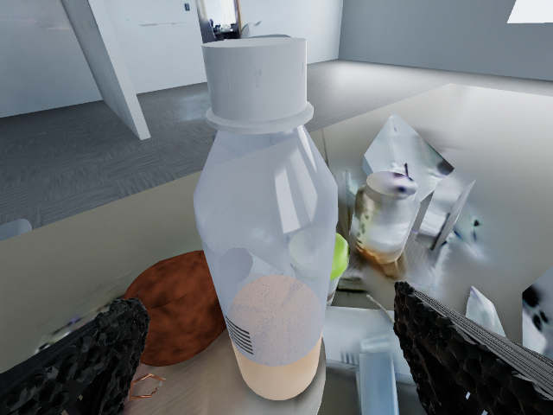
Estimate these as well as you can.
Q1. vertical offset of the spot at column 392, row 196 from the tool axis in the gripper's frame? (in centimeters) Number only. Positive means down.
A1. 8.5

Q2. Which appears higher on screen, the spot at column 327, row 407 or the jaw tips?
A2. the jaw tips

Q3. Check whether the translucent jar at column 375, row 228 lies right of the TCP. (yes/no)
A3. yes

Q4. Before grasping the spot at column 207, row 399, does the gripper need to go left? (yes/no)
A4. yes

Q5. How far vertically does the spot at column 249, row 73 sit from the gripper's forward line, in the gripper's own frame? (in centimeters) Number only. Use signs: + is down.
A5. -7.6

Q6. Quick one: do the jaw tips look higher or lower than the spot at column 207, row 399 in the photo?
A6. higher

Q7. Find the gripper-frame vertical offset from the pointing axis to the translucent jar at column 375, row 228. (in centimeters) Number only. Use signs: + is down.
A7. 14.6

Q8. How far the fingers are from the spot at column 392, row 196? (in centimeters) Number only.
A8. 35.3

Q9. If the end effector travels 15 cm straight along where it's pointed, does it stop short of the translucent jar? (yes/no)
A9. yes

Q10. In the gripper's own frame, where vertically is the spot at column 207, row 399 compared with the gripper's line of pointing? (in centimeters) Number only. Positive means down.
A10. 13.9

